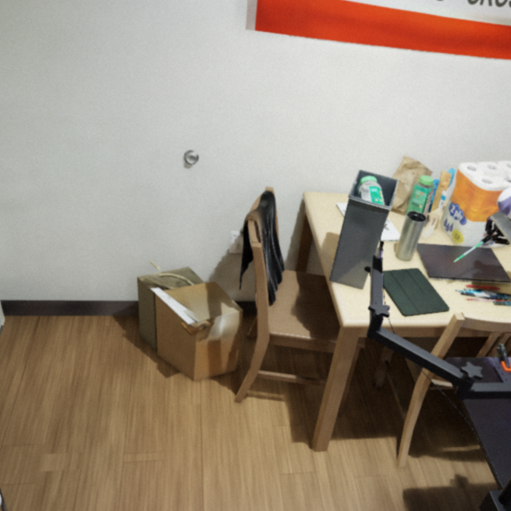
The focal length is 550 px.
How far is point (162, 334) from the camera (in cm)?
251.9
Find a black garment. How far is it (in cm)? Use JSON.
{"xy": [268, 229], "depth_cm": 223.5}
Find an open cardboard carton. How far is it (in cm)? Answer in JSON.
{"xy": [208, 338], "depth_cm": 240.7}
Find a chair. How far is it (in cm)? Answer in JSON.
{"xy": [288, 319], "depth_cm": 229.2}
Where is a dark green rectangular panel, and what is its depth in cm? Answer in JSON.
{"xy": [400, 285], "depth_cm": 205.1}
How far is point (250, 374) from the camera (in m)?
2.365
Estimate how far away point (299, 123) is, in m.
2.323
